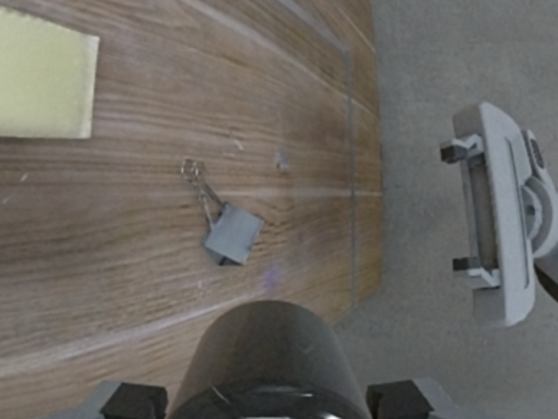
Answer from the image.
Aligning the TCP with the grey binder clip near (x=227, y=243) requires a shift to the left.
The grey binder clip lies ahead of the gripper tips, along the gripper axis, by 27.4 cm.
